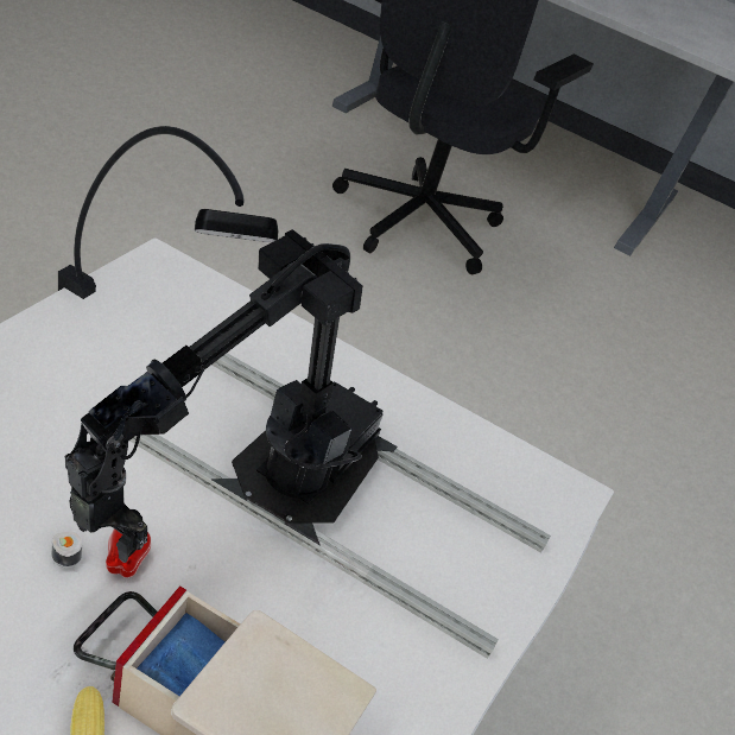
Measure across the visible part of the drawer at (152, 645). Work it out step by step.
Real span: about 14.2 cm
Endpoints: (115, 705), (187, 591)
Span in the image = sqrt((187 - 115)^2 + (705 - 591)^2) = 135 px
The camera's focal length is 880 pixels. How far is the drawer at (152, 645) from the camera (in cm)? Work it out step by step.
Distance from the camera = focal length * real span / span in the image = 880 * 14.2 / 135 = 92.6 cm
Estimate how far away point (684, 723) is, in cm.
194.9
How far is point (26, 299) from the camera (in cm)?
245.4
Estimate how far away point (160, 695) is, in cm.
87.9
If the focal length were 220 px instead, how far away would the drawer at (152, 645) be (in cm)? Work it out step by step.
Distance from the camera = focal length * real span / span in the image = 220 * 14.2 / 135 = 23.1 cm
